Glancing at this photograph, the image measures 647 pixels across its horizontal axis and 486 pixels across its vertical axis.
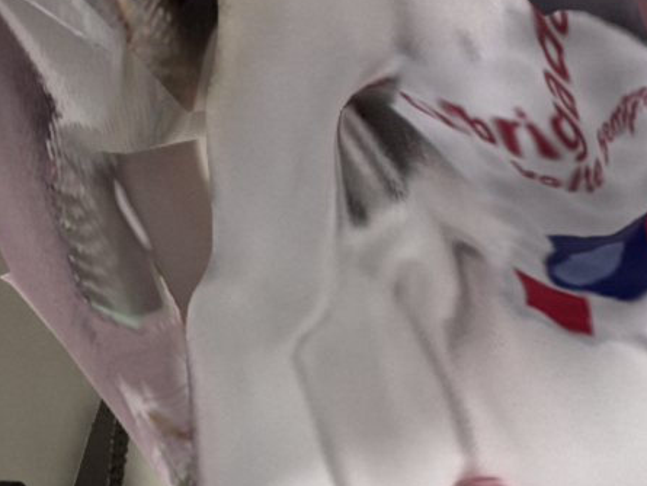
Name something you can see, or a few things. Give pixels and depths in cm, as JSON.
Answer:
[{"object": "pink handled scissors", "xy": [98, 461], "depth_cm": 30.4}, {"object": "crumpled plastic bag", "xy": [566, 275], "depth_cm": 16.0}]

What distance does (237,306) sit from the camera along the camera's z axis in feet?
0.479

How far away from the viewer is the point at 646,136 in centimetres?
14.6

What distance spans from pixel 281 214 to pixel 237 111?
0.051ft

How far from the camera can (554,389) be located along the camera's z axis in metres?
0.166

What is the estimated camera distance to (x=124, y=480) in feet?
1.011

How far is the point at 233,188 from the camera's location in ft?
0.456

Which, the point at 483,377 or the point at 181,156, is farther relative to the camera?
the point at 181,156

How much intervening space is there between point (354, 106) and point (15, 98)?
2.98 inches

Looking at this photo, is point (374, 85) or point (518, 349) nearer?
point (374, 85)

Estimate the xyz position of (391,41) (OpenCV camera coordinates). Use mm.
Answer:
(9, -27, 135)

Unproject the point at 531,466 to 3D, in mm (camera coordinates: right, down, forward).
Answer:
(33, 35, 159)

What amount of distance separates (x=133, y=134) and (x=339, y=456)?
63 mm

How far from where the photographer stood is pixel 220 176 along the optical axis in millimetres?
138

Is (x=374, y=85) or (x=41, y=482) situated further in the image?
(x=41, y=482)

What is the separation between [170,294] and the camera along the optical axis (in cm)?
19.6

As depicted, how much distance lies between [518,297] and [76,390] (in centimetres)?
17.3

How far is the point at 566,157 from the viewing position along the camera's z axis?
133 mm
